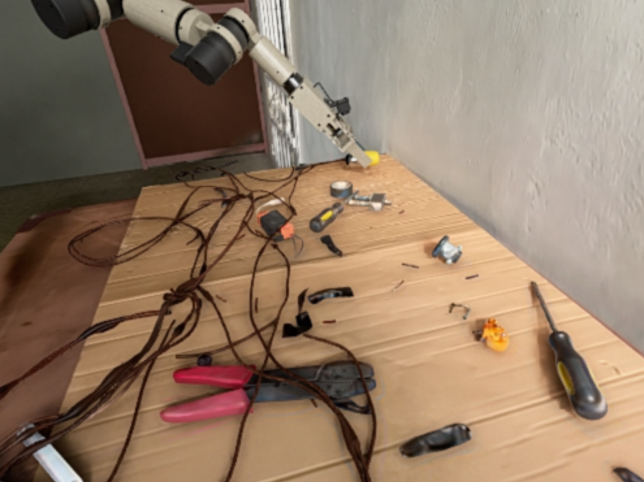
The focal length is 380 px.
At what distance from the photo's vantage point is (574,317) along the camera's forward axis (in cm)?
40.7

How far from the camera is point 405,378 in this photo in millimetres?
353

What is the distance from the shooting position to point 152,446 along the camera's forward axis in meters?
0.312

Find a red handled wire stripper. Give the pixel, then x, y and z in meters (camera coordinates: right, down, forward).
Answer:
[230,400], at (-0.079, 0.138, 0.330)

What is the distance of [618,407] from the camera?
0.317m

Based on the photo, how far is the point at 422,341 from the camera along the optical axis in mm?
391

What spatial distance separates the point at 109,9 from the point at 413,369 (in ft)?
2.432

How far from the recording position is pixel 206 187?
76.0cm

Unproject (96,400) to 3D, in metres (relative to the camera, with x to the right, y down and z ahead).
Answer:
(-0.207, 0.147, 0.352)

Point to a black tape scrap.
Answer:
[627, 474]

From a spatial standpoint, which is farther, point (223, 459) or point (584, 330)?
point (584, 330)

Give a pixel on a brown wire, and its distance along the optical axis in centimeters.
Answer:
[78,408], 33.0 centimeters

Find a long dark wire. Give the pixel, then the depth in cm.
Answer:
(350, 442), 29.2 cm

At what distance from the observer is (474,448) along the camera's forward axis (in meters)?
0.295

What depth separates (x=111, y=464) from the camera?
30.1 cm

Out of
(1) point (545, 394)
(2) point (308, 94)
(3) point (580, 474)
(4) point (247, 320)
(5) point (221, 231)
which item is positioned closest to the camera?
(3) point (580, 474)

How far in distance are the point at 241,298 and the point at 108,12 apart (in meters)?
0.557

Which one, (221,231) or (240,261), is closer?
(240,261)

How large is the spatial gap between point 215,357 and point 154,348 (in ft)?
0.231

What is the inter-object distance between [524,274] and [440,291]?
11.5cm

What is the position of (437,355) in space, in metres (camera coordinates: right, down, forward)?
(0.114, 0.113, 0.374)
